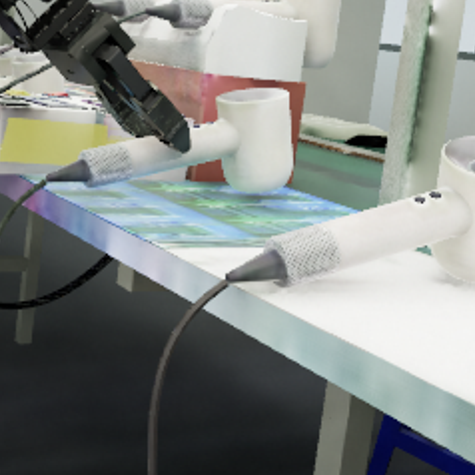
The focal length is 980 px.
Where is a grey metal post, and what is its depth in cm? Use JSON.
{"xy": [406, 180], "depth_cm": 98.4}
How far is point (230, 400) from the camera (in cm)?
275.6
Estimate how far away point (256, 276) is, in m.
0.690
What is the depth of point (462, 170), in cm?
75.7
